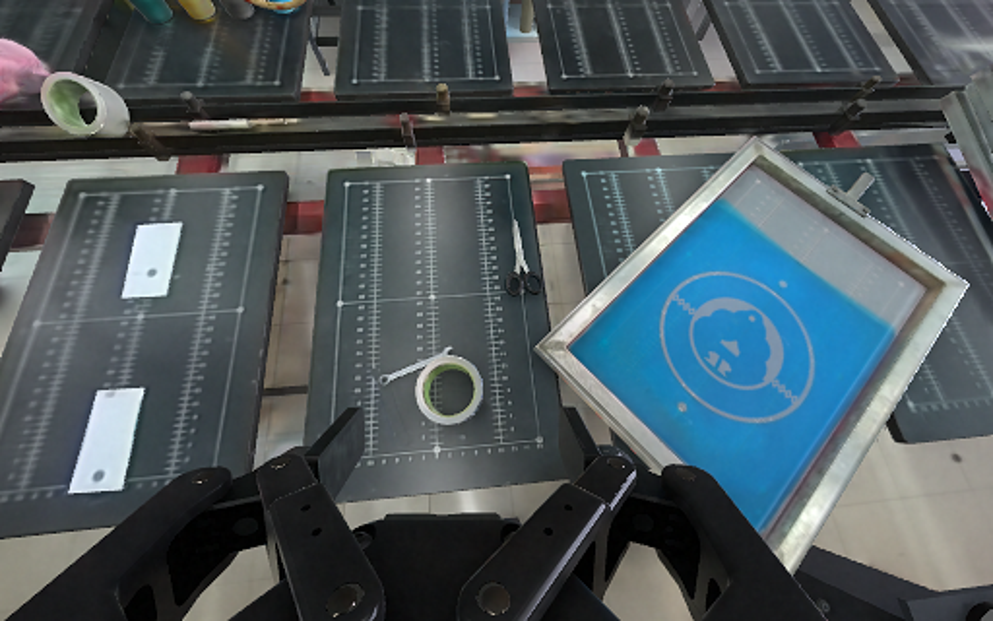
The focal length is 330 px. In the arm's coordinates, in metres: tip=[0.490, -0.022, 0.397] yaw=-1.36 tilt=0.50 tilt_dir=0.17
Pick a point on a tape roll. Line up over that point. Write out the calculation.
Tape roll: at (425, 408)
Spot straight below the gripper: (476, 418)
Gap right in the picture ≈ -0.073 m
Gap up in the picture ≈ 0.014 m
Picture right, in the arm's axes = (cos(yaw), sin(yaw)) = (cos(-1.36), sin(-1.36)) = (0.209, -0.978)
Picture up, in the arm's axes = (-sin(yaw), cos(yaw)) = (0.978, 0.209)
Move = gap right · picture right + gap up · picture up = -0.073 · (0.209, -0.978) + 0.014 · (0.978, 0.209) = (-0.002, 0.074) m
Goal = tip + move = (0.490, -0.022) + (-0.002, 0.074) = (0.488, 0.052) m
Distance to move = √((-0.002)² + 0.074²) = 0.074 m
Already lined up (within 0.02 m)? 0.074 ≥ 0.02, so no
